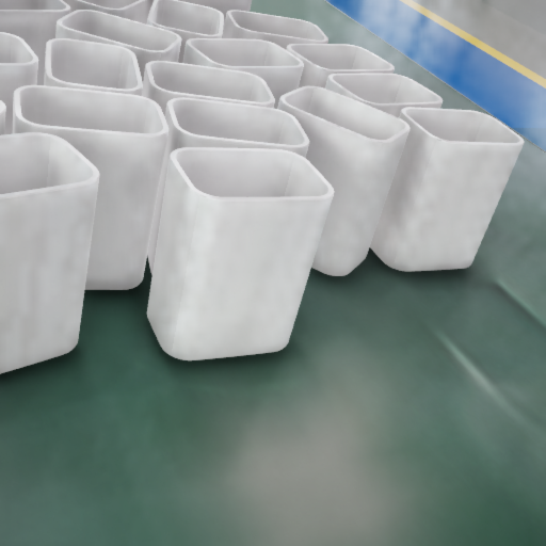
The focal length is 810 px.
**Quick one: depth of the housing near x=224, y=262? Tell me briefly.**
The depth is 214 millimeters.

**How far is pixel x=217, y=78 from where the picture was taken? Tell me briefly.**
Depth: 286 millimeters.

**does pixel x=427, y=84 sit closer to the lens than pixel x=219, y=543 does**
No.

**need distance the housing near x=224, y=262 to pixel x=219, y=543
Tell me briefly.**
They're about 72 millimeters apart.

